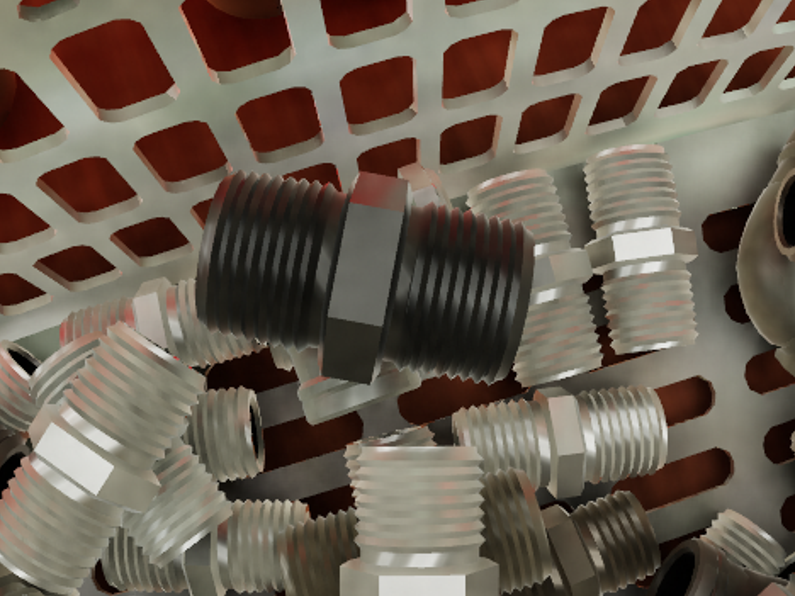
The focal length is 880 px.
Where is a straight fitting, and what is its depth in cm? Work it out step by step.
Pixel: (366, 241)
Opposite edges: (200, 248), (527, 307)
Span in the image = √((527 − 200)² + (307 − 248)²) = 332 px
Real span ≈ 4.6 cm
Distance from the camera = focal length × real span / span in the image = 880 × 4.6 / 332 = 12.2 cm
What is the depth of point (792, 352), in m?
0.173
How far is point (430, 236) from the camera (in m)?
0.120
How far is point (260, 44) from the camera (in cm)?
19.9
